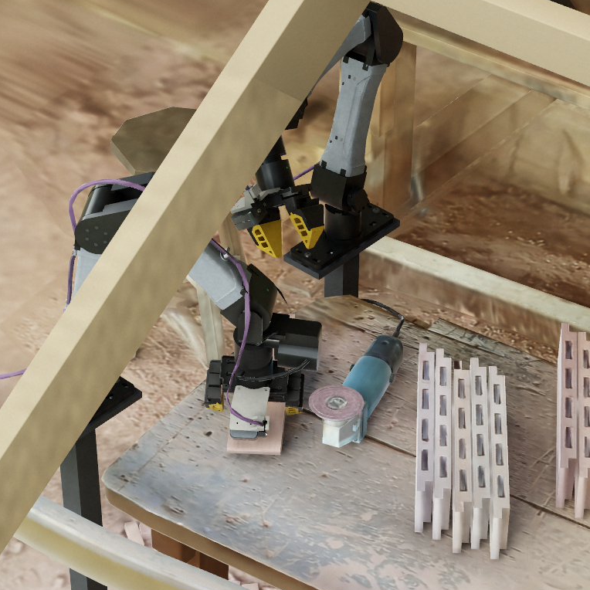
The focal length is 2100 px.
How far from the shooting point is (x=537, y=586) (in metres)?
2.929

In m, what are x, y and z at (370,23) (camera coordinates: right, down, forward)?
(0.119, -0.430, 3.317)

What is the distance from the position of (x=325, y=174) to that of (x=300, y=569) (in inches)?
30.52

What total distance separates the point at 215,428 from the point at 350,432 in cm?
21.5

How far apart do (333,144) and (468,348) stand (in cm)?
40.7

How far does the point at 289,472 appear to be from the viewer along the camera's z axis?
311.5 cm

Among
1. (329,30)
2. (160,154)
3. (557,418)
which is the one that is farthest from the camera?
(160,154)

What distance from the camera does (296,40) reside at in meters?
2.140

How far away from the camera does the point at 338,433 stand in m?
3.102

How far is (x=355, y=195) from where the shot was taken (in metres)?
3.456

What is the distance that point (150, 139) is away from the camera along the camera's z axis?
14.284 ft

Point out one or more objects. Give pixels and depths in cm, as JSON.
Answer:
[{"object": "blue angle grinder", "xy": [364, 393], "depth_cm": 317.2}]

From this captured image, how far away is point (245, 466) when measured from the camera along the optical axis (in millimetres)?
3126

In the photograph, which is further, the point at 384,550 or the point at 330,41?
the point at 384,550

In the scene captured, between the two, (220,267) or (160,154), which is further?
(160,154)

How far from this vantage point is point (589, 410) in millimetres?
3105

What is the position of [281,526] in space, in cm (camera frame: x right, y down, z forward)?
(-1.9, 33.3, 302.4)

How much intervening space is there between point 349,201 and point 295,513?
25.03 inches
